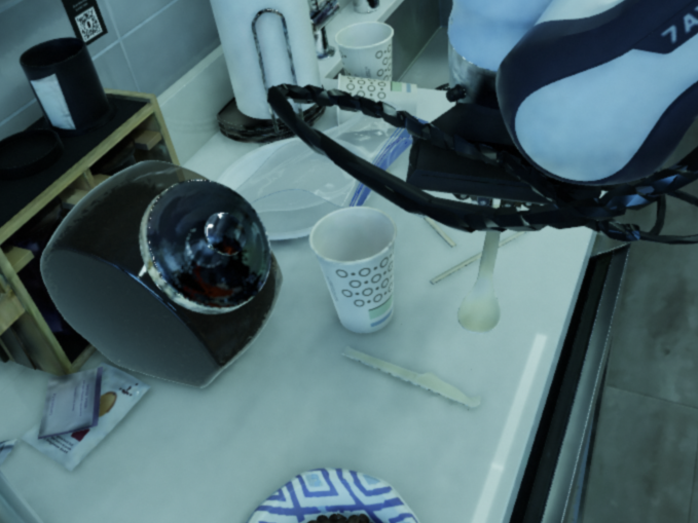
Prompt: If I'm looking through this camera, how far away is the appliance door seen at (579, 417) in centimeters? Digits only.
Response: 71

Prompt: camera to the bowl seen at (316, 487) distance pls
Use centimeters. Digits only.
Response: 60

Prompt: the depth at the spoon seen at (476, 319) in centimeters? Digits only.
Response: 63

Prompt: Work out how far the spoon seen at (476, 319) is from the knife seen at (441, 385). Use centimeters. Digits only.
Response: 10

Prompt: Distance, the appliance door seen at (579, 417) to the shallow round black lid seen at (15, 162) in centimeters? Digits only.
Response: 63

Prompt: Taking depth into account, what's the distance between the bowl seen at (316, 487) and the surface at (670, 346) in centimeters? Digits only.
Response: 142

Prompt: Which is the far one, the patterned paper cup seen at (368, 297) or the surface at (544, 237)?
Response: surface at (544, 237)

